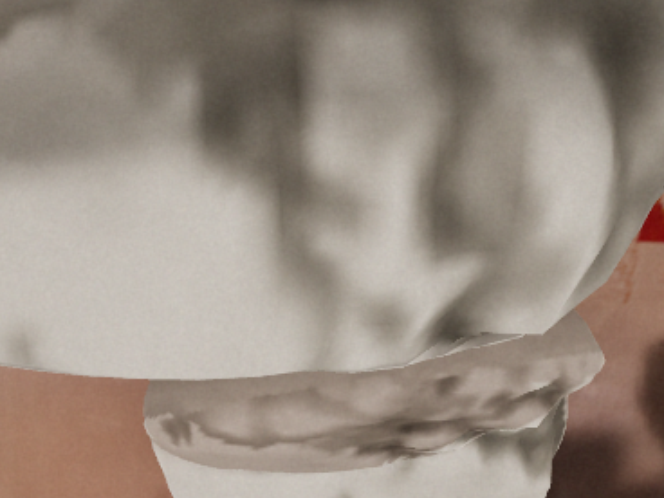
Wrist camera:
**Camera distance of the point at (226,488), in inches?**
about 6.7 inches

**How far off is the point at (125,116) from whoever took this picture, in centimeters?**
about 7.1 centimeters

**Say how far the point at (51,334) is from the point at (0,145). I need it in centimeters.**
about 1.6 centimeters

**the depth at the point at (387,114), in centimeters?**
about 7.1 centimeters

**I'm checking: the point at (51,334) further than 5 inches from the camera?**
no

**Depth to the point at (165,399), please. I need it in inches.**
about 7.2 inches

